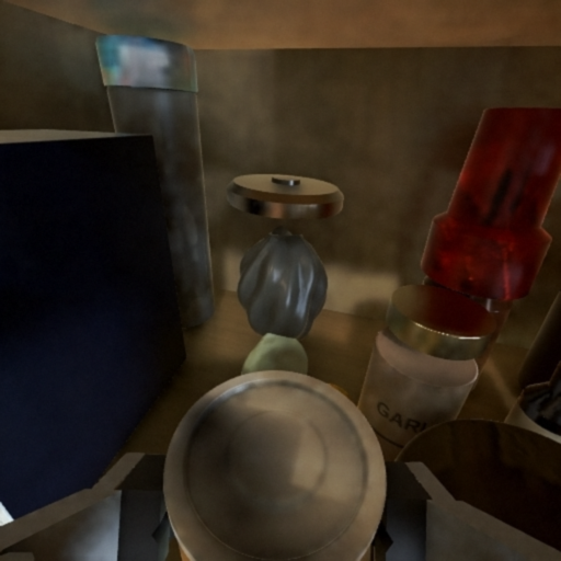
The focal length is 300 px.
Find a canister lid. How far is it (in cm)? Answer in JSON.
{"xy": [247, 195], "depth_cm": 18.4}
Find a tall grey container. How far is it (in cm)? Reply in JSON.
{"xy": [136, 59], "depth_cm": 18.7}
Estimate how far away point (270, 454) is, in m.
0.070
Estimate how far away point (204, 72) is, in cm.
25.8
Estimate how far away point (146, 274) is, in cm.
18.2
